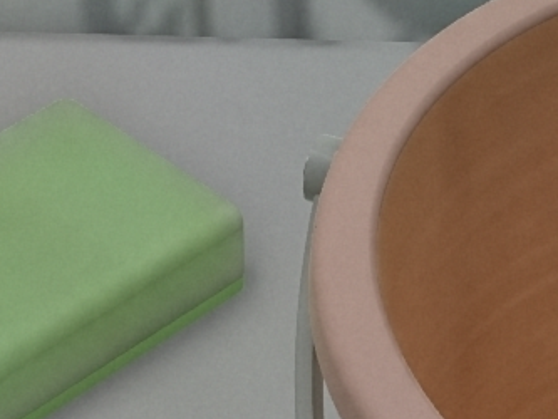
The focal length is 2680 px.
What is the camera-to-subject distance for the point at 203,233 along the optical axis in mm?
660

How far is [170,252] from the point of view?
65.4 cm

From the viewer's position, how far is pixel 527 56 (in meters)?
0.50

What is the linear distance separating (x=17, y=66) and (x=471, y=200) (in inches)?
10.84

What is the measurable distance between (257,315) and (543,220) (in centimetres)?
15.9

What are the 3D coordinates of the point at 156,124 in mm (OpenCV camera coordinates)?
(-33, -23, 733)

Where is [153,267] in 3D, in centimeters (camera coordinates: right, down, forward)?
(-3.1, 1.4, 65.1)

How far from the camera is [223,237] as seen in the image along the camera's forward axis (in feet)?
2.18

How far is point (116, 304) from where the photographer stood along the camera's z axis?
2.116 feet

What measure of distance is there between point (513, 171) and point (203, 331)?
0.17 m

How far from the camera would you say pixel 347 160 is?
1.526 ft

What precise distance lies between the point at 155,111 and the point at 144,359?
0.10 m

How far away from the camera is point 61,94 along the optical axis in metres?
0.74

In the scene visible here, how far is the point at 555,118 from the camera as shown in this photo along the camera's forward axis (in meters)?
0.52

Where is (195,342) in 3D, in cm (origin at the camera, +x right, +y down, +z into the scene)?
(-2.1, 3.3, 66.5)

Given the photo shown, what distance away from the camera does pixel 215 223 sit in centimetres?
66.2

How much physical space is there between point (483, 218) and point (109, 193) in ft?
0.58
